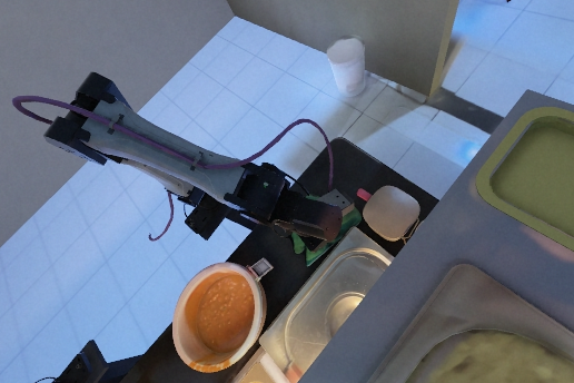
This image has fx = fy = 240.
Input: the white bin at pixel (x=343, y=57), width
No need to be exact.
Output: Looks like 22 cm.
Input: Teleop here, how wide is the round food container at pixel (x=227, y=322) so I can set the jaws? No need to be exact.
Output: My estimate is 22 cm.
Input: What's the z-distance of the round food container at pixel (x=227, y=322) from the camera? No need to be exact.
Output: Looks like 58 cm.
